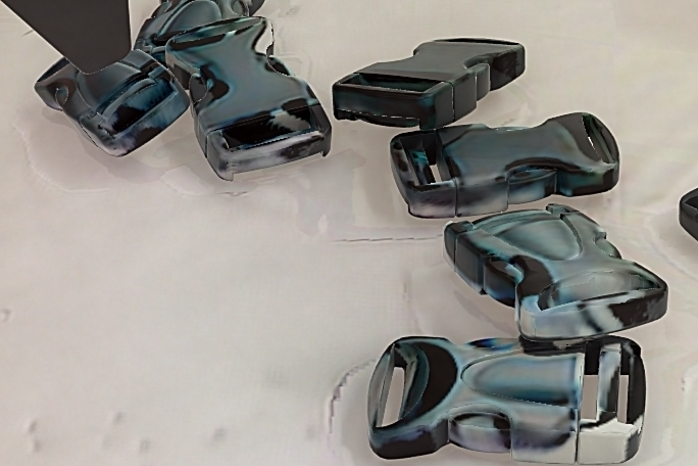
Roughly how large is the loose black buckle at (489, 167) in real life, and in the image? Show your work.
Actual span ≈ 4.8 cm
Edges: (394, 178), (619, 153)
Apparent span = √((619 − 394)² + (178 − 153)²) = 226 px
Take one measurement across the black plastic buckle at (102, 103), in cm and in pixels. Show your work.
Actual span ≈ 2.3 cm
Edges: (77, 129), (150, 56)
Apparent span = √((150 − 77)² + (129 − 56)²) = 103 px
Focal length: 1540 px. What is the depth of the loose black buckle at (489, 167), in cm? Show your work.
Distance = focal length × actual span ÷ apparent span = 1540 × 4.8 ÷ 226 = 32.7 cm
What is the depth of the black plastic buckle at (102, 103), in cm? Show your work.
Distance = focal length × actual span ÷ apparent span = 1540 × 2.3 ÷ 103 = 34.4 cm
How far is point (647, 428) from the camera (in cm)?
26.9
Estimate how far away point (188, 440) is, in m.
0.28
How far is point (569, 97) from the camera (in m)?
0.36
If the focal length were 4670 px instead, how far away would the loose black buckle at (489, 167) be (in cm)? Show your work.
Distance = focal length × actual span ÷ apparent span = 4670 × 4.8 ÷ 226 = 99.2 cm
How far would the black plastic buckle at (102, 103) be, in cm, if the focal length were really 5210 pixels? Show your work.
Distance = focal length × actual span ÷ apparent span = 5210 × 2.3 ÷ 103 = 116.3 cm
